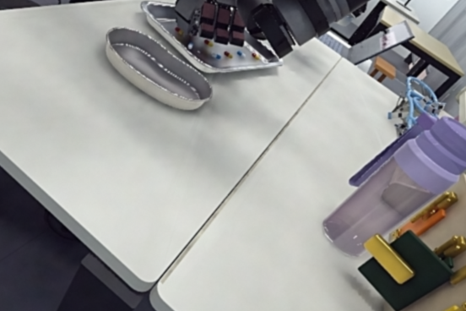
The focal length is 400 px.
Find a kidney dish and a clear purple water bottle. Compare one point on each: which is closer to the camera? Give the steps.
Kidney dish: pixel (137, 53), depth ≈ 61.4 cm
Clear purple water bottle: pixel (376, 214), depth ≈ 44.4 cm
Compare the depths: 44.4 < 61.4
Closer: clear purple water bottle
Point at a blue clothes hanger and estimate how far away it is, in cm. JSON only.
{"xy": [433, 108], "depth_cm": 100.1}
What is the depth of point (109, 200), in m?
0.373
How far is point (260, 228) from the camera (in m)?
0.446
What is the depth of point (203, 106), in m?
0.592
